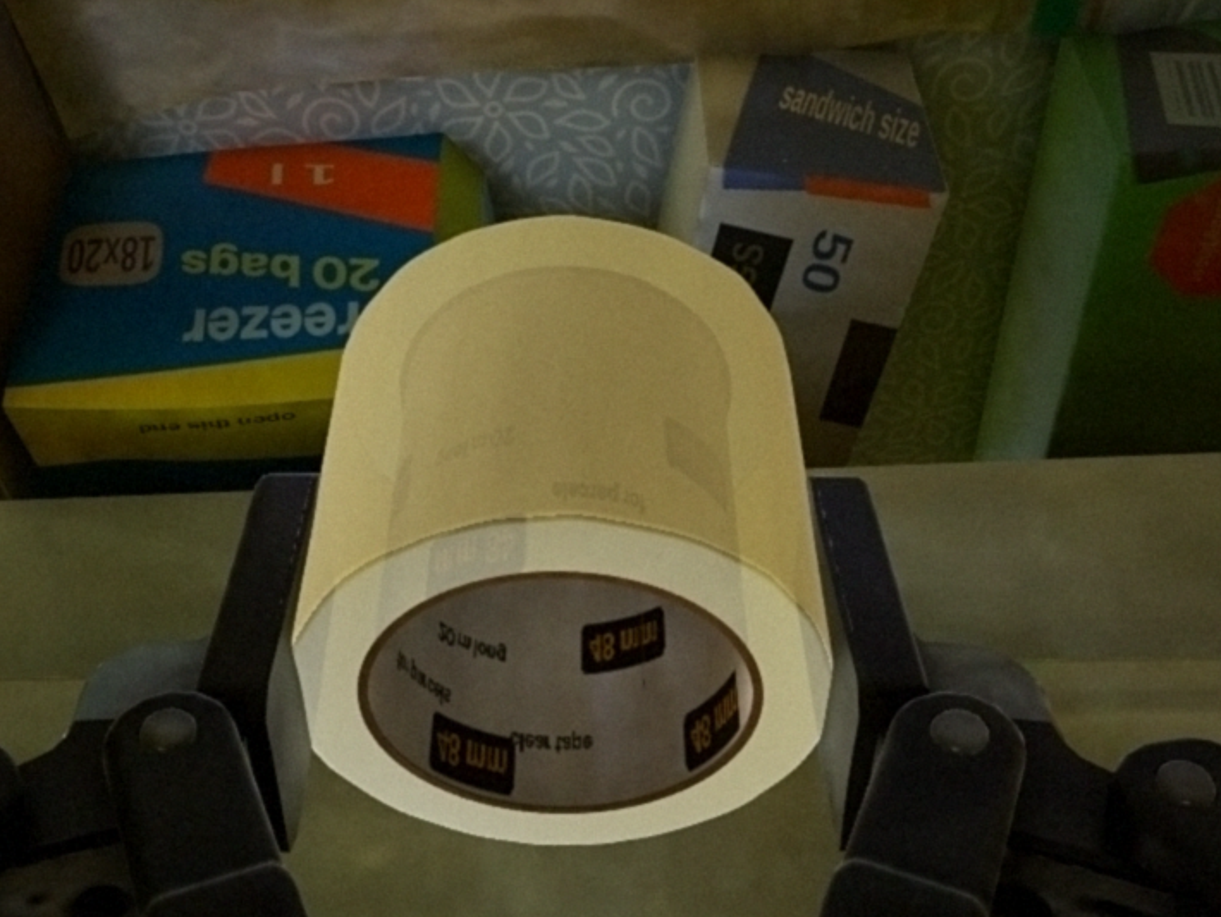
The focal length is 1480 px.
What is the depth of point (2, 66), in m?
0.32
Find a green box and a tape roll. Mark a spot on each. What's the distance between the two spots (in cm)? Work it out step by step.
Green box: at (1196, 128), depth ≈ 29.0 cm
Tape roll: at (506, 575), depth ≈ 14.2 cm
Offset in the image plane ≈ 15.0 cm
Depth offset = 29.0 - 14.2 = 14.8 cm
Straight-line distance = sqrt(offset in the image plane^2 + depth offset^2) = sqrt(15.0^2 + 14.8^2) = 21.1 cm
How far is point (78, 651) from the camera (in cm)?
27.0
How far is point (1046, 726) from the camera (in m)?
0.14
